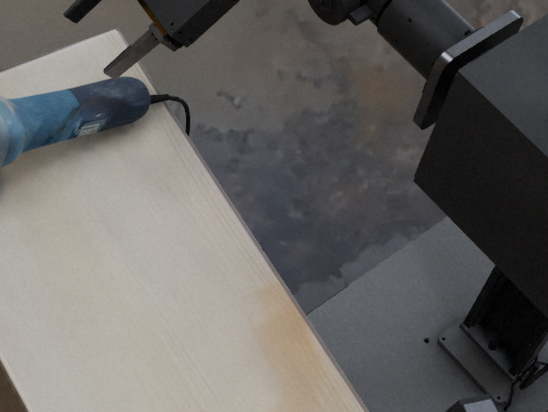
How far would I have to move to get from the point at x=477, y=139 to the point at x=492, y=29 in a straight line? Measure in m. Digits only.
0.15
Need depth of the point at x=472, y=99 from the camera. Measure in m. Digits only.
1.62
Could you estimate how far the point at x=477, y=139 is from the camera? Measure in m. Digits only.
1.65
